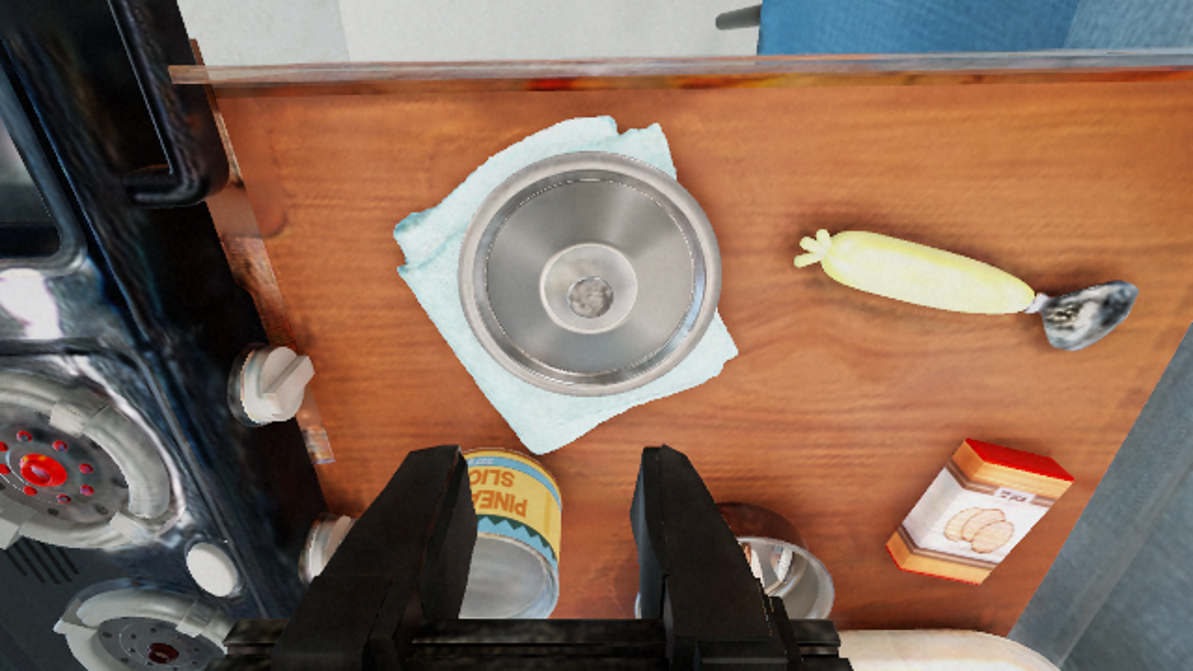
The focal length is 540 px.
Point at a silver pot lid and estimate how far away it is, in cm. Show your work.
Location: (644, 274)
Endpoints: (457, 273), (721, 273)
Span in pixels = 721 - 457 = 264 px
Physical span: about 9.9 cm
Depth = focal length * physical span / span in pixels = 540 * 9.9 / 264 = 20.2 cm
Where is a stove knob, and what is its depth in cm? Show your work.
Location: (278, 386)
Endpoints: (259, 419), (289, 348)
Span in pixels = sqrt((289 - 259)^2 + (419 - 348)^2) = 77 px
Physical span: about 3.0 cm
Depth = focal length * physical span / span in pixels = 540 * 3.0 / 77 = 21.0 cm
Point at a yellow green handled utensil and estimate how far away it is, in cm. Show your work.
Location: (951, 291)
Endpoints: (796, 258), (1121, 320)
Span in pixels = sqrt((1121 - 796)^2 + (320 - 258)^2) = 331 px
Physical span: about 13.2 cm
Depth = focal length * physical span / span in pixels = 540 * 13.2 / 331 = 21.5 cm
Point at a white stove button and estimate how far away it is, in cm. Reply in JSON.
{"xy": [217, 561], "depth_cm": 22.6}
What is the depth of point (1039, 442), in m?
0.258
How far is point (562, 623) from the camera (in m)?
0.089
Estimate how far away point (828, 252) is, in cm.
19.8
